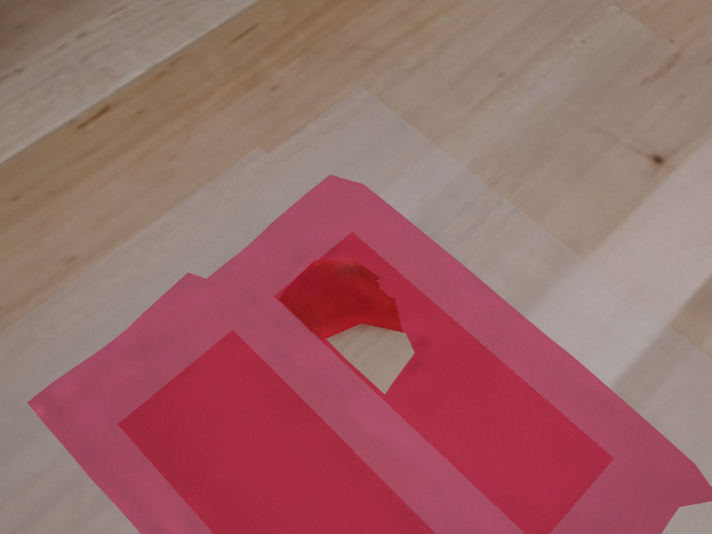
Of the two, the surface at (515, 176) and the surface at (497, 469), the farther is the surface at (515, 176).
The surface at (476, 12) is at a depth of 13.8 inches.
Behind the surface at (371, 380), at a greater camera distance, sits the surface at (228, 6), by 3.1 inches.
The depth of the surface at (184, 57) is 12.9 inches.
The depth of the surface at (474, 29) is 13.6 inches.
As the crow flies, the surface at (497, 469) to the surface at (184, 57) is 7.6 inches.
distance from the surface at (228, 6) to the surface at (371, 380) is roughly 6.7 inches
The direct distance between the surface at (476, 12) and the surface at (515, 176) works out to 3.3 inches.
